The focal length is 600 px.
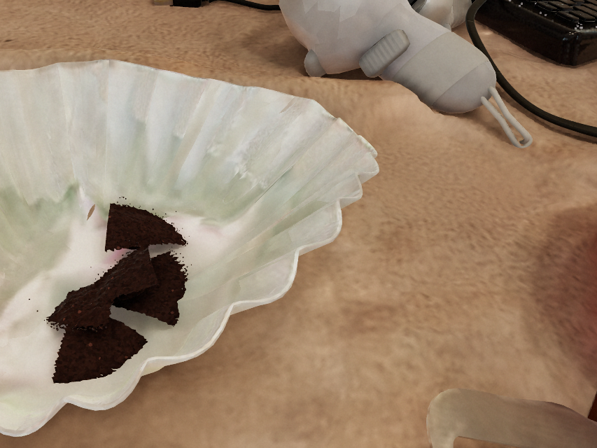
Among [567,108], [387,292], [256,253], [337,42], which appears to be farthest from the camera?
[567,108]

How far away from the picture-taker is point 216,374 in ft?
0.617

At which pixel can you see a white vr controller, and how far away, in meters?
[367, 36], 0.331 meters

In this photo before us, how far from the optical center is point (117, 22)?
0.372 metres

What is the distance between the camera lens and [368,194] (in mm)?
270

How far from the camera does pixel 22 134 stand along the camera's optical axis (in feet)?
0.730

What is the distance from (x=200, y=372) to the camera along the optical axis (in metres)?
0.188

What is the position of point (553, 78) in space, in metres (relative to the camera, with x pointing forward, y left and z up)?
(0.393, -0.166, 0.095)

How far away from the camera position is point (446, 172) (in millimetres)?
293

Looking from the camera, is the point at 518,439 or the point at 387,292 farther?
the point at 387,292

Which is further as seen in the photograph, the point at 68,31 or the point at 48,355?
the point at 68,31

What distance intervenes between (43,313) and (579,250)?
0.695 ft

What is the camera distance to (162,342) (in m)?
0.185

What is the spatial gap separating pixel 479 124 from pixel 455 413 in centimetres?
21.7

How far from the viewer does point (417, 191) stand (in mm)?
277

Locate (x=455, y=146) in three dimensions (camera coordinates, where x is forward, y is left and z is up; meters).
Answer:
(0.312, -0.081, 0.040)

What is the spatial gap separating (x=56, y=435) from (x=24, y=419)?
31 mm

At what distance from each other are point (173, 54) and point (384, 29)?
12.0 cm
